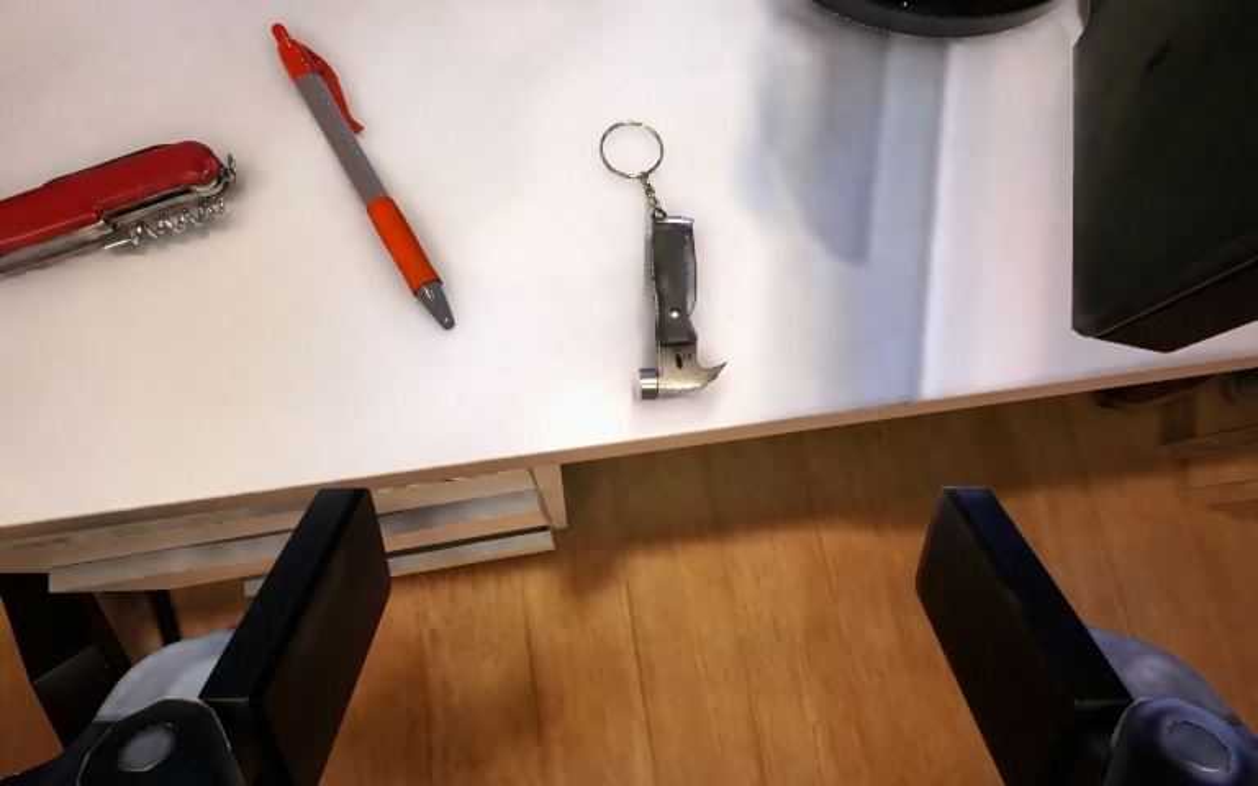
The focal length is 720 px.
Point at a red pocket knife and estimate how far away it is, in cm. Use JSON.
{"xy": [153, 185], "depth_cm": 25.4}
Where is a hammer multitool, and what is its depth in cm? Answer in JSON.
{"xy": [678, 280], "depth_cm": 26.3}
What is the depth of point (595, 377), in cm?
26.7
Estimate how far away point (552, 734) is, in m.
0.910
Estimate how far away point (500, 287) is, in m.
0.272
